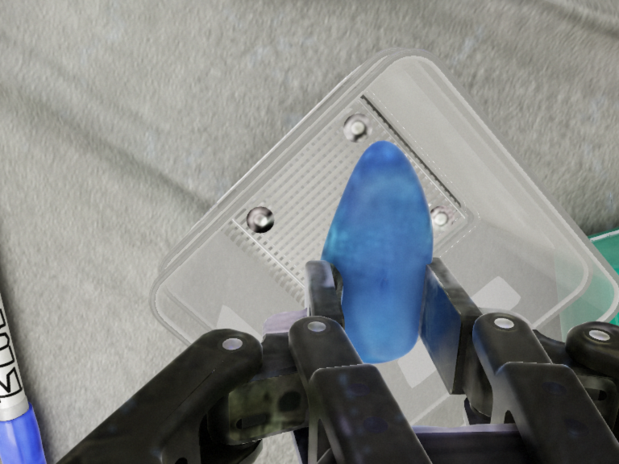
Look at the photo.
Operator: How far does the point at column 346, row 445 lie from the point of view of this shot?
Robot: approximately 84 millimetres
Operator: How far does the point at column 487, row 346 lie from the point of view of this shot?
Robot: approximately 119 millimetres
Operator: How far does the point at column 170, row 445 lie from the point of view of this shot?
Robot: approximately 93 millimetres
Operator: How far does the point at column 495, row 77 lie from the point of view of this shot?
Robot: approximately 242 millimetres
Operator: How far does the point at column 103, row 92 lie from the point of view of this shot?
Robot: approximately 231 millimetres
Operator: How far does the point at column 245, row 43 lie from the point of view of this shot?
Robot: approximately 229 millimetres
